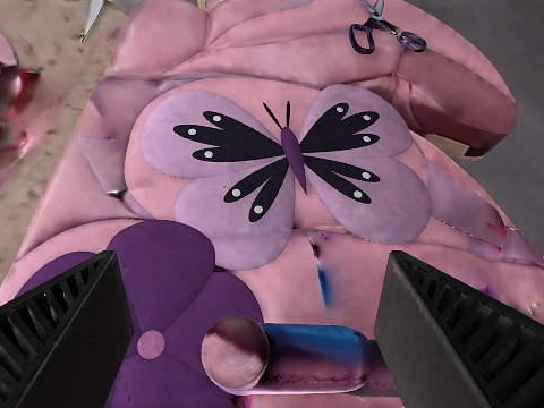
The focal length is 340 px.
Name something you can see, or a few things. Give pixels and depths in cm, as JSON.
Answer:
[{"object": "blue pneumatic stapler", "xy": [306, 348], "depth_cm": 19.4}, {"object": "dark handled scissors", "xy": [371, 22], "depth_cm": 58.6}, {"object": "white tapered strip", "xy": [99, 5], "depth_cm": 66.9}]

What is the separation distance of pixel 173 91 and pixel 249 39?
0.166m

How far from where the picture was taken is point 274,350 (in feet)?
0.625

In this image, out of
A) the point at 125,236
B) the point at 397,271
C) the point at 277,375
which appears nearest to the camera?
the point at 397,271

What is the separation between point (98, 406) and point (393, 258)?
0.071 meters

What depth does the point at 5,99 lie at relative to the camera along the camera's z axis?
1.733 ft

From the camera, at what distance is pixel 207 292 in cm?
32.7

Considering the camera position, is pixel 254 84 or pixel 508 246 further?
pixel 254 84

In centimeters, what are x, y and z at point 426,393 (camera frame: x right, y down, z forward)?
(2.9, 3.5, 6.4)

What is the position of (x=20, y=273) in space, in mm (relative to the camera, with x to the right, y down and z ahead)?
(-247, 68, 315)

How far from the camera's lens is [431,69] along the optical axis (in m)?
0.563

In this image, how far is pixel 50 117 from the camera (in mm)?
522

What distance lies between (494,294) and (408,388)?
35.6 centimetres

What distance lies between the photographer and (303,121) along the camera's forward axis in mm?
471

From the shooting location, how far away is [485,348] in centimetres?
6.7

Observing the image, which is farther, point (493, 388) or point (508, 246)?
point (508, 246)

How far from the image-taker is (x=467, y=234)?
1.310 feet

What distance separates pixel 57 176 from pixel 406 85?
52.0 cm
